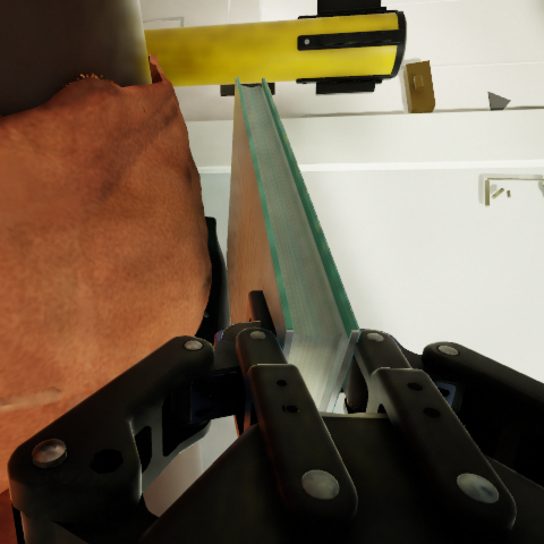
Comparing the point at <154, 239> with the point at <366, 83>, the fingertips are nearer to the point at <154, 239>.
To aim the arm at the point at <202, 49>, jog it 4.3 cm to the left and 14.4 cm up.
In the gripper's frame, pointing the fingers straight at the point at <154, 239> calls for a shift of 5.5 cm to the left and 2.3 cm up.
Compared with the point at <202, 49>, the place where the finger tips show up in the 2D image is lower.
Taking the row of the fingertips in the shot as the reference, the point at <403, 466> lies below it.
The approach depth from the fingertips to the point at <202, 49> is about 37.7 cm.
